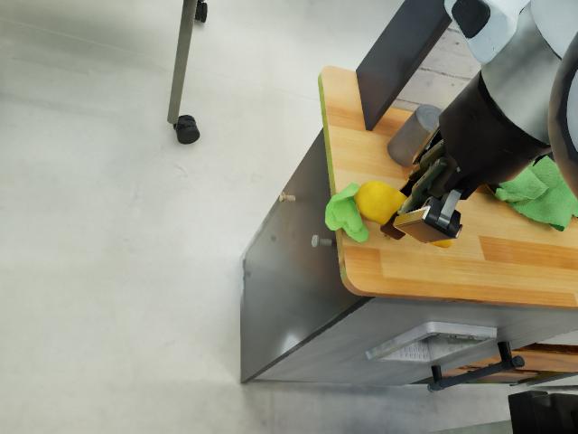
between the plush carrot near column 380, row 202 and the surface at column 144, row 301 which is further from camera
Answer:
the surface at column 144, row 301
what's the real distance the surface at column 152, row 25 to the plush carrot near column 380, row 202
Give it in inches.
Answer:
44.1 in
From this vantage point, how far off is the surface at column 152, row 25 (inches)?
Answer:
51.4 in
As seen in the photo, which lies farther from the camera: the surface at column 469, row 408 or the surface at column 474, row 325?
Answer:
the surface at column 469, row 408
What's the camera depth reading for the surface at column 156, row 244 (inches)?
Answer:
39.4 in
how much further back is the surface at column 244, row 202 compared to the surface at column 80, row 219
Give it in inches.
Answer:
6.2 in
